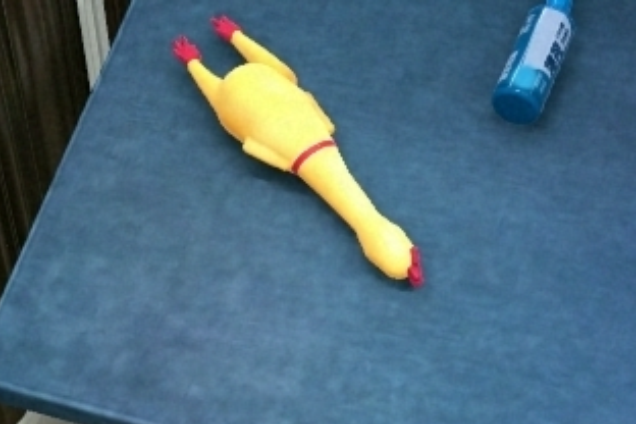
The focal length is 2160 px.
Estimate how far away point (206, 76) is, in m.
1.893
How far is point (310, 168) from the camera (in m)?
1.829
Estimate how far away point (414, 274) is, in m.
1.783
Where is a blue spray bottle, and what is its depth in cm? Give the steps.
Position in the image: (522, 66)
Edges: (508, 121), (557, 8)
Size in the image = sqrt((557 - 508)^2 + (121 - 8)^2) = 123 px
True size ≈ 11.2 cm
Distance = focal length * true size / size in the image = 2160 * 11.2 / 123 = 196.7 cm
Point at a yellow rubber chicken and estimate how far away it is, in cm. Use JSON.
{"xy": [261, 115], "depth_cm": 183.8}
